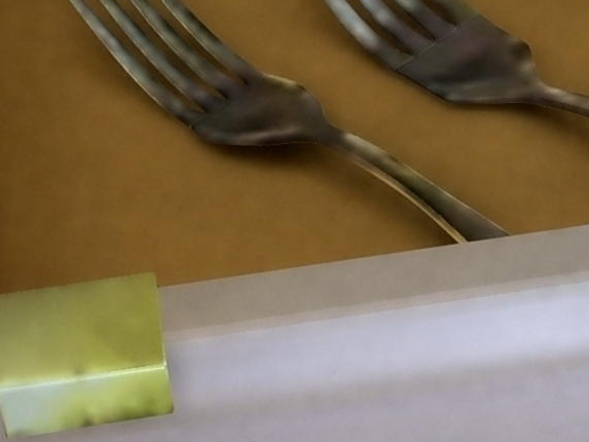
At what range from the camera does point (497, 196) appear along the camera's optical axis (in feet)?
2.055

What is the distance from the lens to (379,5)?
66.7cm

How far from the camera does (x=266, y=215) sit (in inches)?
24.76

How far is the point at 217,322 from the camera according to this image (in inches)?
17.89

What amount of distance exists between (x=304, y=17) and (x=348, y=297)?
227mm

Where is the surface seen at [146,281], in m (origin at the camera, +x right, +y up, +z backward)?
(-0.023, -0.009, -0.462)

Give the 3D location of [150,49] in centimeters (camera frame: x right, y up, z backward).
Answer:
(-3.2, 3.8, -66.2)

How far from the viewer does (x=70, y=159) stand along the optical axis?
64.7 cm

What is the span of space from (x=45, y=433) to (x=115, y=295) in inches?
0.93

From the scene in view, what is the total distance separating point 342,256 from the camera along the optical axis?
0.618 m

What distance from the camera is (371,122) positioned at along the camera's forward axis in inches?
25.48

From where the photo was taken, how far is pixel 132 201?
2.086ft

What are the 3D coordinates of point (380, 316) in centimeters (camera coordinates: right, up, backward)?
(1.3, -1.4, -45.4)

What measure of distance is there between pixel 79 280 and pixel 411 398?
175 millimetres

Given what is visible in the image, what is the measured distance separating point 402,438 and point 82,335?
5.2 centimetres

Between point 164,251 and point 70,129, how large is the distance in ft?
0.152

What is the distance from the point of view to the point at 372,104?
65.2 centimetres
